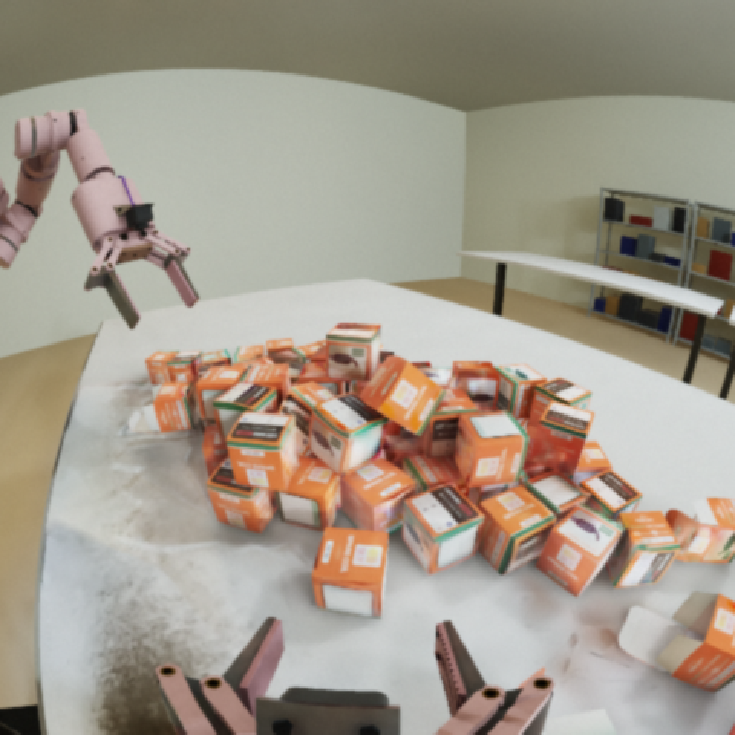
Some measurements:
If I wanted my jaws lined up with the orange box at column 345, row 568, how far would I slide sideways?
13 mm left

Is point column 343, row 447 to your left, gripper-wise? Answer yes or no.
Yes

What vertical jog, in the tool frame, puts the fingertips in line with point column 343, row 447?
87 mm up

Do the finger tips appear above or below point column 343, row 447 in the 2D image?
Below

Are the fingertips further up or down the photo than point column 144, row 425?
Down

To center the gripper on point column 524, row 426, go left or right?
Right

